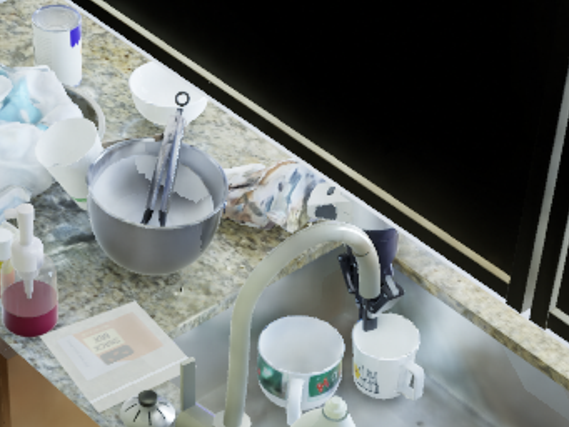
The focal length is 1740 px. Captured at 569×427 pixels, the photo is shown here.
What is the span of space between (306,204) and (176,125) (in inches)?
8.89

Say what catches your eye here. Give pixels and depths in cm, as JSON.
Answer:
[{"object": "metal mixing bowl", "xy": [182, 246], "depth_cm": 227.8}, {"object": "utensil", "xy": [174, 120], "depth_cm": 237.1}, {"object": "large white mug", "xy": [292, 347], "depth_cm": 246.1}]

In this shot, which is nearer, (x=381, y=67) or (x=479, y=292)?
(x=381, y=67)

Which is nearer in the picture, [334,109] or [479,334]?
[334,109]

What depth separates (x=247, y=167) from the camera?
2501 millimetres

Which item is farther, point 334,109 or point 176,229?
point 176,229

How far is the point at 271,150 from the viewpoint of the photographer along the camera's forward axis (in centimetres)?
259.6

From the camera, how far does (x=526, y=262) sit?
1424mm

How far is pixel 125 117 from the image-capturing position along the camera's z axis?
264.1 cm

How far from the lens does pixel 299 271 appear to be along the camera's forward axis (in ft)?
7.970

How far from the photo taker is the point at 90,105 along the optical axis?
100.19 inches

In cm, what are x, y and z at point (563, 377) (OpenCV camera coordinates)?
(36.2, 21.3, 225.2)

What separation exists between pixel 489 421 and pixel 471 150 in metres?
1.044

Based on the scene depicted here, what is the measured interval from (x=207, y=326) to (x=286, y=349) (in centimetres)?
16.6

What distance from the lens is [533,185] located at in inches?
54.39

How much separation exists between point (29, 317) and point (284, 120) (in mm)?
729

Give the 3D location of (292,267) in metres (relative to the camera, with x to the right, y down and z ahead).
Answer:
(0.012, 0.075, 2.404)

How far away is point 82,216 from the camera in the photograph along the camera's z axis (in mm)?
2451
